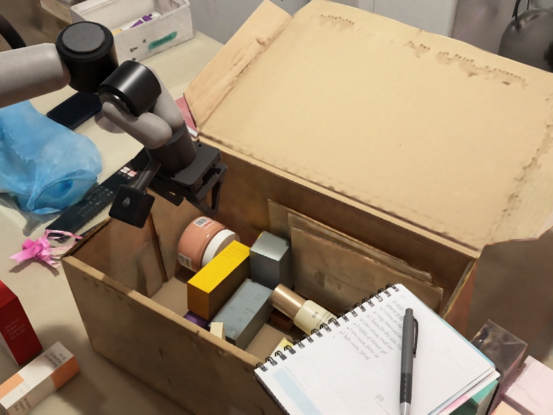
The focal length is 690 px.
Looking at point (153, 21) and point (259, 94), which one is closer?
point (259, 94)

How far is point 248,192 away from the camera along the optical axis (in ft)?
3.568

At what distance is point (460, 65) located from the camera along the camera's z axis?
43.41 inches

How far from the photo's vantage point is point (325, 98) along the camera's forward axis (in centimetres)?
109.3

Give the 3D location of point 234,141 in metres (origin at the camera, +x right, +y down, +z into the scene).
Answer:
(-0.065, -0.102, 1.062)

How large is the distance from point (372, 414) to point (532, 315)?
0.502 m

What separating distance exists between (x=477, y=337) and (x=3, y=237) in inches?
33.44

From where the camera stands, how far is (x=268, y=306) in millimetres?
1085

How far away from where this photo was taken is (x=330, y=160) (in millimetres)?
1020

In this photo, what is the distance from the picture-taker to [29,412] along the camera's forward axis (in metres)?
1.008

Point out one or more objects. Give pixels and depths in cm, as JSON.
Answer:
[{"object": "red box", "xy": [23, 342], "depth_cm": 104.2}, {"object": "pink ribbon bow", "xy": [35, 247], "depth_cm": 119.7}, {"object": "yellow small box", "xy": [220, 273], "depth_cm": 104.3}, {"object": "pink jar", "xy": [188, 253], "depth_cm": 111.9}, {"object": "blue plastic bag", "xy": [26, 154], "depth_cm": 129.0}]

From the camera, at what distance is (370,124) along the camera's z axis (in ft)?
3.469

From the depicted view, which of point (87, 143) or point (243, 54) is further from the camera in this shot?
point (87, 143)

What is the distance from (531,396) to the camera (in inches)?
32.72

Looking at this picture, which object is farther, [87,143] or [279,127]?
[87,143]

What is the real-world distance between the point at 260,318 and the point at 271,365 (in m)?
0.304

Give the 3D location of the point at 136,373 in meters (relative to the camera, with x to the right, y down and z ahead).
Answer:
(-0.210, 0.249, 1.034)

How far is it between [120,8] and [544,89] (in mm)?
1093
